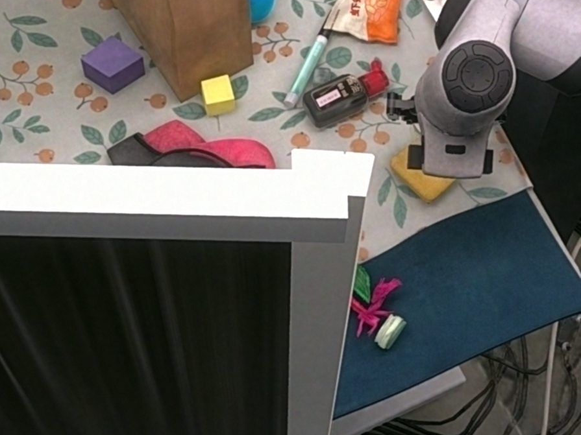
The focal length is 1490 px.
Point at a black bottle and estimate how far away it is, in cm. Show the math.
Pixel: (325, 96)
Edge pixels: (306, 113), (365, 86)
Span in pixels = √((365 − 306)² + (113 − 86)²) = 65 px
True span ≈ 8.2 cm
Depth = focal length × true span / span in pixels = 1490 × 8.2 / 65 = 188.0 cm
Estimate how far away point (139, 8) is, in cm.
178.4
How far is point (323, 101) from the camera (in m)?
1.864
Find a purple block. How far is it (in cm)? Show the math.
Pixel: (113, 73)
Edge pixels: (97, 45), (127, 85)
Span in pixels = √((127 − 97)² + (85 − 45)²) = 50 px
True span ≈ 6.7 cm
Depth = focal length × true span / span in pixels = 1490 × 6.7 / 50 = 199.7 cm
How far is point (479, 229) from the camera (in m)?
1.829
